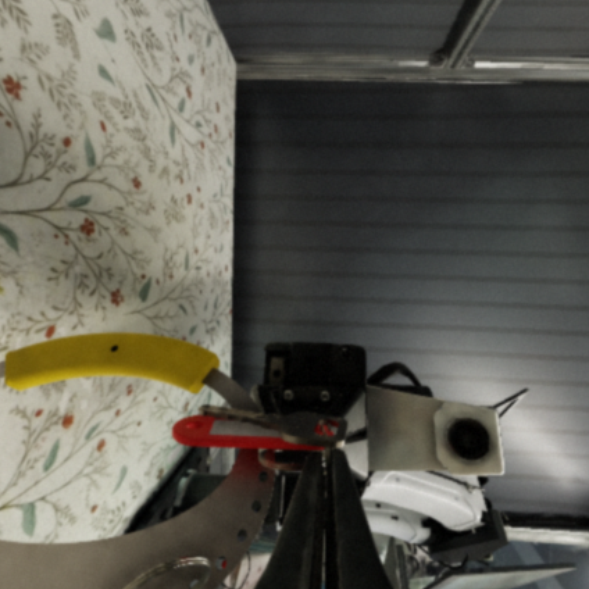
Query: left or right to line up w/ the spot at (75, 200)?
Result: Left.
Query: left or right to line up w/ the spot at (42, 349)?
Result: Left.
Query: Estimate depth: the spot at (42, 349).
Result: 4.9 in.
Query: Along the approach vector, what's the offset from the TCP to the spot at (75, 200)?
Result: 8.2 in.
